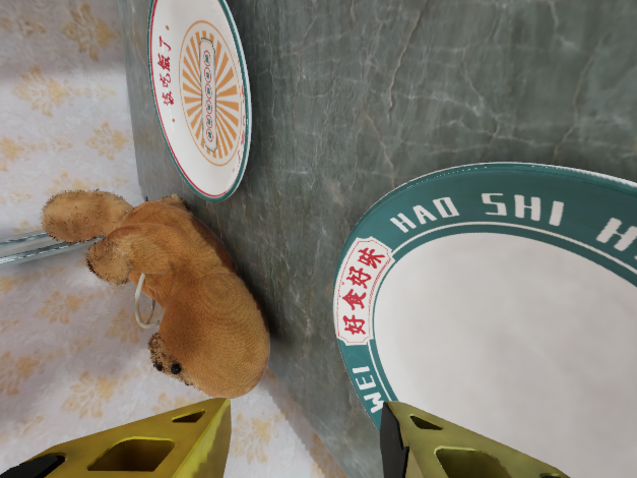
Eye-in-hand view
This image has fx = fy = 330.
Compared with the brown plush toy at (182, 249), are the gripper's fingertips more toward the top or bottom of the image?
bottom
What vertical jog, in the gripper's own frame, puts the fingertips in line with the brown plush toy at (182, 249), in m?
down 0.037 meters
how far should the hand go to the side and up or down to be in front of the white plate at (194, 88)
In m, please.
left 0.106 meters / up 0.104 meters
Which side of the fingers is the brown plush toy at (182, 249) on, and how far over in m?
left 0.121 meters
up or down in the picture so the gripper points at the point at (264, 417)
down
